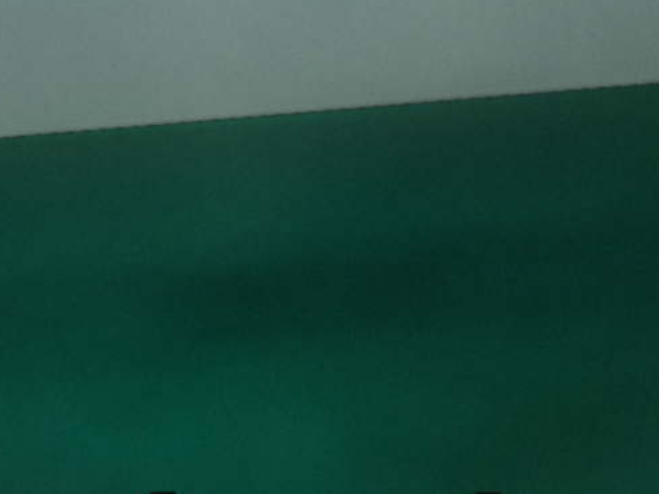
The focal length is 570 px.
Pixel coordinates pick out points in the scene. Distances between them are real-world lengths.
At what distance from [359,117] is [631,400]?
15.6cm

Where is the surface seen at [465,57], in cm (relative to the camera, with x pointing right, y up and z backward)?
(3.8, 5.2, -16.0)

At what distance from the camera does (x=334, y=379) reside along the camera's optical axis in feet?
0.699

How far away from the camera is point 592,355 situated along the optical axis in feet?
0.685

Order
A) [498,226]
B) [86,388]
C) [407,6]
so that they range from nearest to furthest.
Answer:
[407,6] < [498,226] < [86,388]

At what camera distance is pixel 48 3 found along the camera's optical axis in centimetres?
15.3

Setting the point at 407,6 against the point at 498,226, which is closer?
the point at 407,6

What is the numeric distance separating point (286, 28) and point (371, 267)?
7.9cm

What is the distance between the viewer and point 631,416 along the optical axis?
0.223m

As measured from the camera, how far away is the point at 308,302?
7.75 inches

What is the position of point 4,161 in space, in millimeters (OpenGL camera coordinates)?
(-99, 26, -172)

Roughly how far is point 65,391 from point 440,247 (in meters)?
0.152

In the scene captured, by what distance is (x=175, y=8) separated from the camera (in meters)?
0.154

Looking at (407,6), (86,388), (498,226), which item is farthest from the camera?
(86,388)

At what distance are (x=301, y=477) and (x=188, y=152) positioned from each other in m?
0.147

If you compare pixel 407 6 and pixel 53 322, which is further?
pixel 53 322

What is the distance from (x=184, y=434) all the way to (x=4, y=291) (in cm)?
8.7

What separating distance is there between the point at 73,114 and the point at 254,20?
6.0 centimetres

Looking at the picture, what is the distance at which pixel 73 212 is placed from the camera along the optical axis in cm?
18.0

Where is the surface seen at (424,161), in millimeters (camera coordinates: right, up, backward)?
(29, 26, -174)

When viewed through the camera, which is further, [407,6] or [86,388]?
[86,388]

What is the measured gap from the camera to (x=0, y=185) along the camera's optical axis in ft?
0.577

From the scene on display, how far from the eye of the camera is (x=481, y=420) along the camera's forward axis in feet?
0.734
